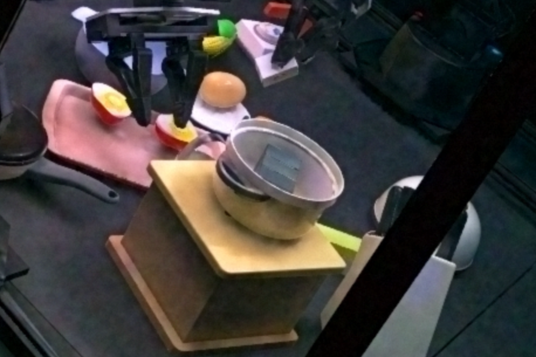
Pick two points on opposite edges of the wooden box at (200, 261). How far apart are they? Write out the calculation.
Physical span ≈ 18.6 cm
Edges: (132, 218), (295, 322)
Span in pixels = sqrt((295 - 132)^2 + (322 - 218)^2) = 193 px
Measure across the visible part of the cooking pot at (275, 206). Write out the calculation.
Physical span ≈ 10.7 cm
Edges: (221, 154), (327, 207)
Span in pixels = sqrt((327 - 221)^2 + (207 - 154)^2) = 119 px
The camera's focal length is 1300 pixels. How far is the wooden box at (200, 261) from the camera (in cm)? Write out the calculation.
Distance = focal length * physical span / span in pixels = 1300 * 18.6 / 193 = 125.3 cm
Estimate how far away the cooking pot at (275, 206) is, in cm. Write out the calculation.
Distance = focal length * physical span / span in pixels = 1300 * 10.7 / 119 = 116.9 cm
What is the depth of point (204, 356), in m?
1.20
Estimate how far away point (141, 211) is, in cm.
125.1
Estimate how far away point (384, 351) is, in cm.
122.1
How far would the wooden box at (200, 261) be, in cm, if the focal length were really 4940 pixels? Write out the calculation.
Distance = focal length * physical span / span in pixels = 4940 * 18.6 / 193 = 476.1 cm
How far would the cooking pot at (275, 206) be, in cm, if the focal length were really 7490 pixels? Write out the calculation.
Distance = focal length * physical span / span in pixels = 7490 * 10.7 / 119 = 673.5 cm
